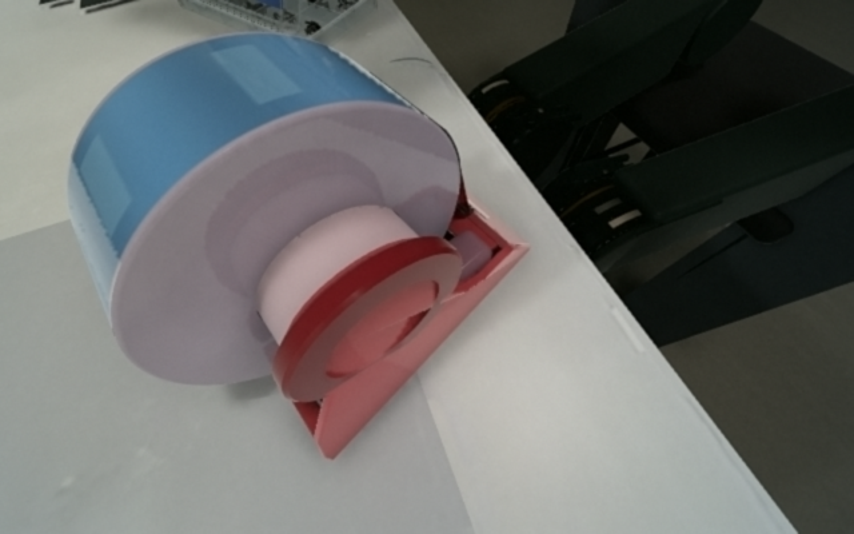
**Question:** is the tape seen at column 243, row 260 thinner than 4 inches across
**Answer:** yes

